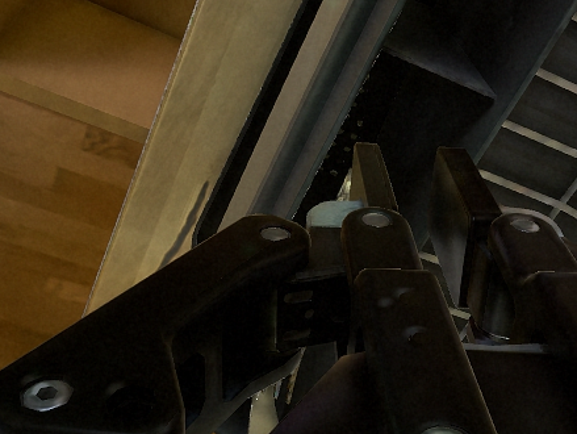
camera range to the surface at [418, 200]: 11.1 inches
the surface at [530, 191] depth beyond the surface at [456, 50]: 4.3 inches
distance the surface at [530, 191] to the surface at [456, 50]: 5.4 inches
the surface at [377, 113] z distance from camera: 11.6 inches
